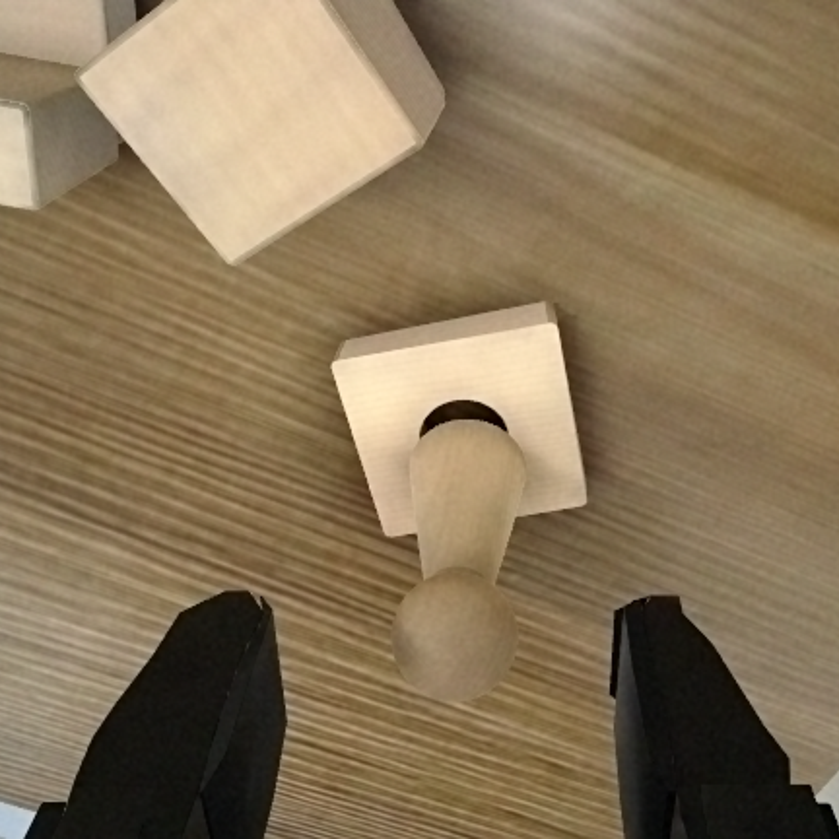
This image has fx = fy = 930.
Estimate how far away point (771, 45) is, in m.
0.16
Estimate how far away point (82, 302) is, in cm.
18.8
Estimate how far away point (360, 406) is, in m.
0.19
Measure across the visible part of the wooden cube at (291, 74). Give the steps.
Physical size ≈ 3.9 cm
Edges: (149, 170), (386, 12)
Size in the image = √((386 − 149)² + (170 − 12)²) = 285 px
